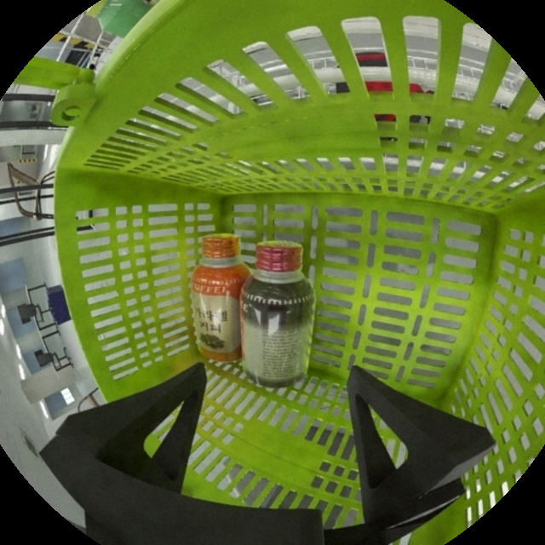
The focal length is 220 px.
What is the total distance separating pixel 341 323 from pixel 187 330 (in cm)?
16.8

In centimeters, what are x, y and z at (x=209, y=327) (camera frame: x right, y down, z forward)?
(-6.1, 5.3, 20.3)

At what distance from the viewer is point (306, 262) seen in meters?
0.21

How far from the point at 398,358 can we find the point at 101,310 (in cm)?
191.5

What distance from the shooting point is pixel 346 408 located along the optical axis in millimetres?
175

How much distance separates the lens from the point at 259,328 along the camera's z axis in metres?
0.17

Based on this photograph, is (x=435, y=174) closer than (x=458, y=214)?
No

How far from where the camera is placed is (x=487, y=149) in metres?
0.04

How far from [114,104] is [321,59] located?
499mm

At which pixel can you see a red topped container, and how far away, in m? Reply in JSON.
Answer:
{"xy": [280, 300], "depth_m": 0.161}

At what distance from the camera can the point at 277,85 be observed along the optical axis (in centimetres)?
4.7

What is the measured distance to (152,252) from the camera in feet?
0.62

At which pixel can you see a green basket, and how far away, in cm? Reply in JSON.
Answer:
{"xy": [131, 77], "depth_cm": 3.5}

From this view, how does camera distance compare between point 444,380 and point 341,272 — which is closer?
point 444,380

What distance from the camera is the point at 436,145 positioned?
0.06m

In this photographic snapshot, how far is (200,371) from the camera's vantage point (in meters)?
0.10

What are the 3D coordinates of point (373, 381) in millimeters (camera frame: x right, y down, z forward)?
(42, 45, 77)

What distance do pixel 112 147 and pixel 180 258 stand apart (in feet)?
0.47

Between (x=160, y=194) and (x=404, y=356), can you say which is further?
(x=404, y=356)
